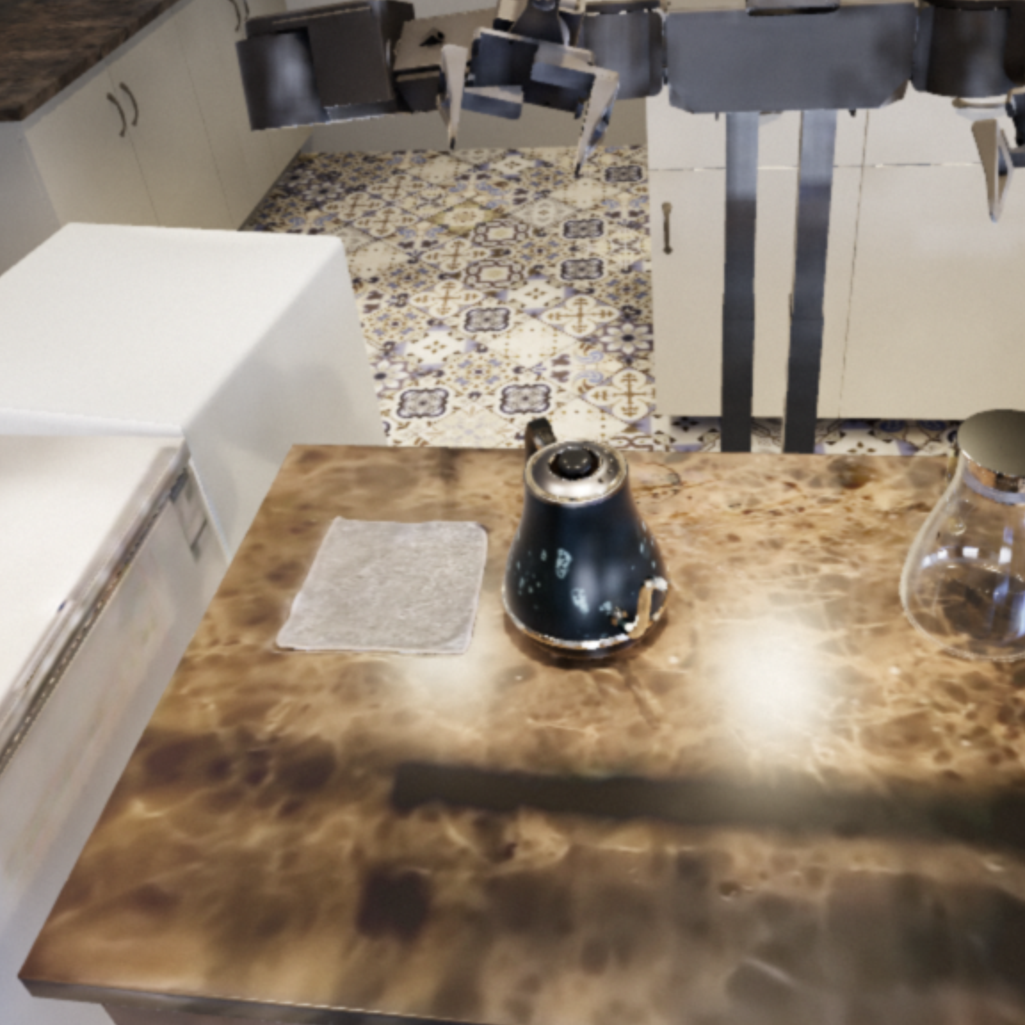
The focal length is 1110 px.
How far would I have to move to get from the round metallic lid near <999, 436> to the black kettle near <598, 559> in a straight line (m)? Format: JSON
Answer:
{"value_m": 0.346}
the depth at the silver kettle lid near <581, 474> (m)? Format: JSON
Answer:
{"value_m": 0.962}
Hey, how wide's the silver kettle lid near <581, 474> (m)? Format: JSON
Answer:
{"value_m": 0.079}
